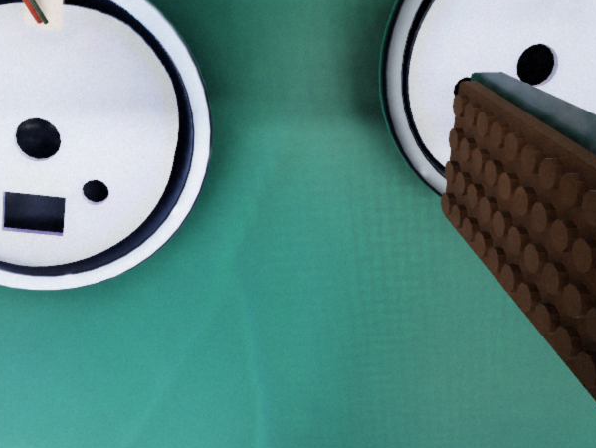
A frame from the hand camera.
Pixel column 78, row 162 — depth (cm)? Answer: 12.9 cm
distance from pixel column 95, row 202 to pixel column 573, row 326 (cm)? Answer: 9.8 cm
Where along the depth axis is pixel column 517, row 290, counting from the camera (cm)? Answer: 7.5 cm
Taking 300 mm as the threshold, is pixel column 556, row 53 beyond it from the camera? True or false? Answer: false
